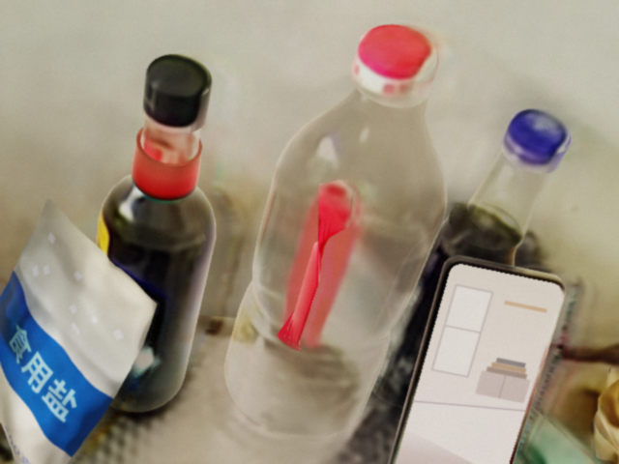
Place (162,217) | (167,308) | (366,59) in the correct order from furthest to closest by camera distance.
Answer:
(167,308)
(162,217)
(366,59)

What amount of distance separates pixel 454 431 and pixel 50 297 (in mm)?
251

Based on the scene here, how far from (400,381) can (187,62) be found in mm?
278

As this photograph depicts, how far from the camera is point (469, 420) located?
604 millimetres

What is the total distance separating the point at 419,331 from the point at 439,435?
0.064 meters

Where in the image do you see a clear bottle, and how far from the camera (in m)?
(369,262), 0.521 m

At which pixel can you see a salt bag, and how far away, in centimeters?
(47, 391), 56.1 centimeters

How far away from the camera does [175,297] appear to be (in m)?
0.552

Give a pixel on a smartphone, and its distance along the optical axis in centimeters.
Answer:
[475,385], 59.7 centimeters

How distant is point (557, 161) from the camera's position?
545 mm

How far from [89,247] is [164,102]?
0.113 meters

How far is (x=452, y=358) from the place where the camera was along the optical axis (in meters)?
0.591

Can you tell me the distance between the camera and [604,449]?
26.69 inches

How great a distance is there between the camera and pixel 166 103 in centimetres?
46.9

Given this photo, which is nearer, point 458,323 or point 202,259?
point 202,259

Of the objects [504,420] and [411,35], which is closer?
[411,35]

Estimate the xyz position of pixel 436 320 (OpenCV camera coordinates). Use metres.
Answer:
(0.074, 0.051, 0.583)

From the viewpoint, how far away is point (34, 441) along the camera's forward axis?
0.566m

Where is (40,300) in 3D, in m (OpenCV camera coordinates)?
(-0.151, 0.038, 0.562)

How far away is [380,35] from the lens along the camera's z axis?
477 millimetres
